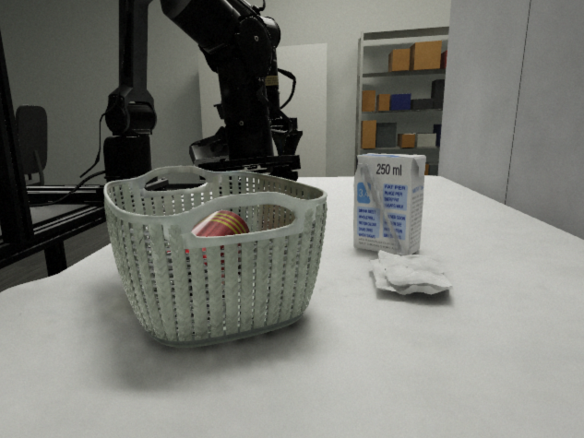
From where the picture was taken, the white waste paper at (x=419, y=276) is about 35cm away.
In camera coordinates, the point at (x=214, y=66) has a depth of 50cm.
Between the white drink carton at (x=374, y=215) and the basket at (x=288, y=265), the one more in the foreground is the basket.
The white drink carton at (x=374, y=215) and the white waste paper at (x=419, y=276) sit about 13cm from each other.
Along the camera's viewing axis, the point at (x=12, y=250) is 56cm out.
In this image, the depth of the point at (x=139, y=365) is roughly 24cm.
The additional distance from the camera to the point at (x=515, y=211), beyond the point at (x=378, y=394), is 45cm.
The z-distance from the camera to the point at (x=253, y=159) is 48cm.
